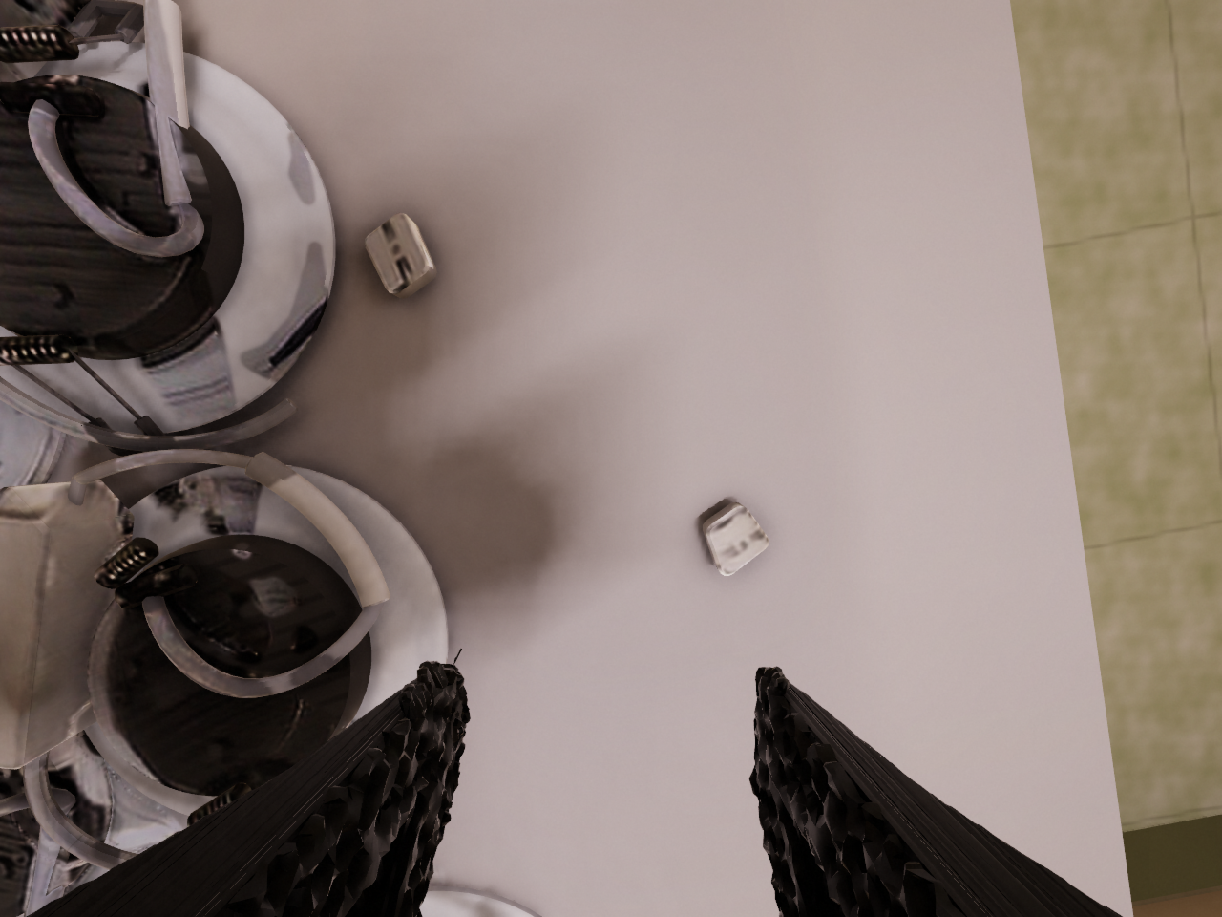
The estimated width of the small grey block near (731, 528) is 19 mm.
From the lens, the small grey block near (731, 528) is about 186 mm away.
